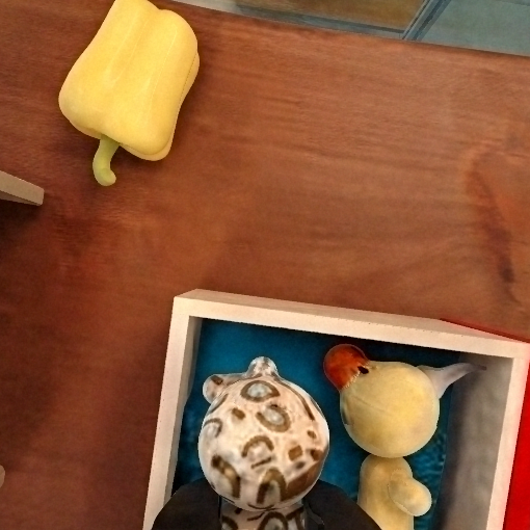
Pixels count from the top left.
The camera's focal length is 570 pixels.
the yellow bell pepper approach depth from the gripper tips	5.0 cm
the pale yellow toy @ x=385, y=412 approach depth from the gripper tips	1.2 cm
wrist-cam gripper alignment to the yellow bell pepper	left: 5.8 cm, up: 14.3 cm
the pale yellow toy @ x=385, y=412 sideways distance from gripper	right: 3.9 cm
